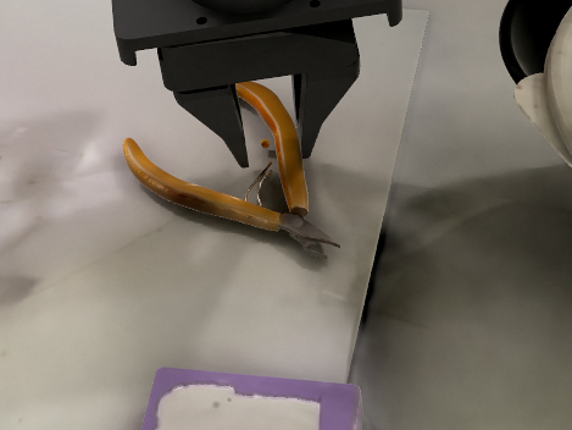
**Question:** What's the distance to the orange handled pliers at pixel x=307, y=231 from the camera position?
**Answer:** 24.4 in or so.

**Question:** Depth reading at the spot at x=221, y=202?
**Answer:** That's 24.8 in.

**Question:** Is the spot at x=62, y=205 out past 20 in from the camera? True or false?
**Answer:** true

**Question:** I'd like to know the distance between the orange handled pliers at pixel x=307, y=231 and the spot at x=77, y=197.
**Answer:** Roughly 4.0 in.

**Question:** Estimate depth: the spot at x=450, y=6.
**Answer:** It's roughly 27.9 in from the lens.

